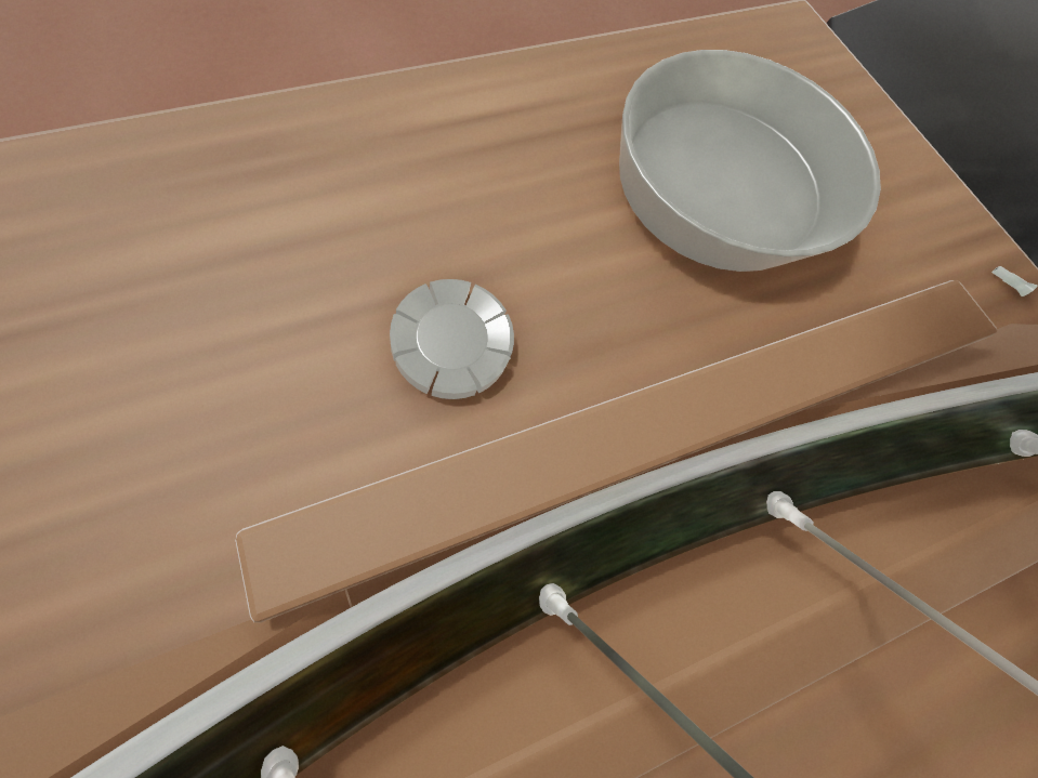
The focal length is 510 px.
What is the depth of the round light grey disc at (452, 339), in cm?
16.6
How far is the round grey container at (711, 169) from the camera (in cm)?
19.8
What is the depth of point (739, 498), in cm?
13.7
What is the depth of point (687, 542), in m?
0.134
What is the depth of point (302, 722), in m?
0.102
